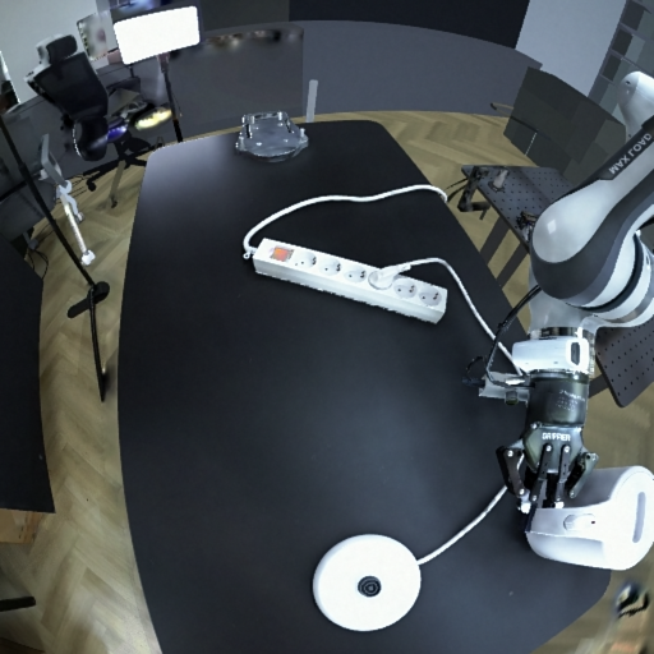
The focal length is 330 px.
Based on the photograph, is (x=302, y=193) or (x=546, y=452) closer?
(x=546, y=452)

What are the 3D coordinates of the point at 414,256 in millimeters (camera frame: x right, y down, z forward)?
(165, -133, 606)

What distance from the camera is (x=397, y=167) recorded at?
758 mm

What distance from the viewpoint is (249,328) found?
511 millimetres

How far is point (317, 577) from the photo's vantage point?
1.075 feet

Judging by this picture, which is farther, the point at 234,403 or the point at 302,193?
the point at 302,193

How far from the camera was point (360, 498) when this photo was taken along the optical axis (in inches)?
15.50

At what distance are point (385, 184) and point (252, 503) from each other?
0.688m

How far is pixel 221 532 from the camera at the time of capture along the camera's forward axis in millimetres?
360

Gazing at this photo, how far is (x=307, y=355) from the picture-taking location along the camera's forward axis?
1.618 ft

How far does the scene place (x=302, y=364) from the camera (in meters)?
0.486

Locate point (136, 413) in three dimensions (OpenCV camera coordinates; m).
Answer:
(-0.283, 0.128, 0.429)

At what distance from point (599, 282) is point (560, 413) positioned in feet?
0.488

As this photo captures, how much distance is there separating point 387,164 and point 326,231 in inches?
12.10

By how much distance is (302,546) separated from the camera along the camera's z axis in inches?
14.12

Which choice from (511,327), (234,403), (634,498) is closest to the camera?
(634,498)

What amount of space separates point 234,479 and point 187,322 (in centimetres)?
25.9

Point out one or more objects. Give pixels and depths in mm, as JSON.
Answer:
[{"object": "white power strip", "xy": [296, 258], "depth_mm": 552}]
